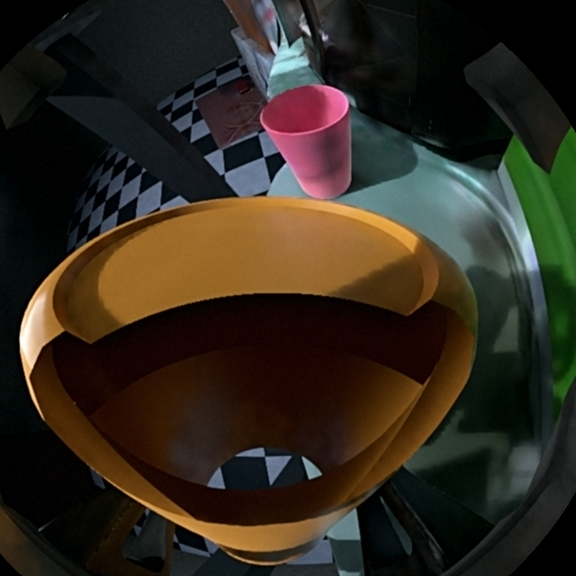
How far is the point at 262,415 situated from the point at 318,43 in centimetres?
35.8

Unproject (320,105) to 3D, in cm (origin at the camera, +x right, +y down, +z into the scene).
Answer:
(3.5, -17.9, 19.7)

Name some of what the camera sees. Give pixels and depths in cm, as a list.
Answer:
- plain pink cup (311, 114): 21.1 cm
- tall orange yellow cup (185, 320): 2.0 cm

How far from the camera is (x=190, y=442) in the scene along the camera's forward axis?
72 millimetres

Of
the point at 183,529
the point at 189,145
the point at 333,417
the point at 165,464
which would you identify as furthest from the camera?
the point at 183,529

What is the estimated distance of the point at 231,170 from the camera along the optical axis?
1.440 meters

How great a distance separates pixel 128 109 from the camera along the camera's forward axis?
0.171 metres

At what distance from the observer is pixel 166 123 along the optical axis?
0.239 metres

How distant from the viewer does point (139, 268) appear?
2.2cm

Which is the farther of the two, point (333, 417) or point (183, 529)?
point (183, 529)

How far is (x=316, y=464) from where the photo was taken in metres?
0.116

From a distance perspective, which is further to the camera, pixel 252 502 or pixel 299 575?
pixel 299 575

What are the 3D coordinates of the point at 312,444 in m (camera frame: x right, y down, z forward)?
(0.014, 0.075, 0.103)

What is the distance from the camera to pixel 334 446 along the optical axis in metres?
0.082

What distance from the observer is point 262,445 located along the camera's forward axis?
12.7 centimetres

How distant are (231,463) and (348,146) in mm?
1350

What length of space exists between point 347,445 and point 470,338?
2.62 inches
